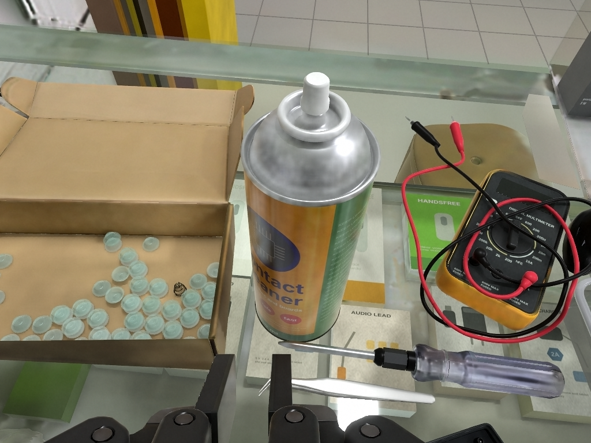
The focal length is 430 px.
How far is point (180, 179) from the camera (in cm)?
33.9
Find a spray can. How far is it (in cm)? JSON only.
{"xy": [296, 287], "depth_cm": 23.7}
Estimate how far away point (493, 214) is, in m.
0.338
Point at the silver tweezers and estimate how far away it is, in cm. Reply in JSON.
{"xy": [336, 386], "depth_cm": 27.6}
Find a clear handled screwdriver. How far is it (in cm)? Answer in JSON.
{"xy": [423, 364], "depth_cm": 27.2}
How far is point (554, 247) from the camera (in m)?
0.322
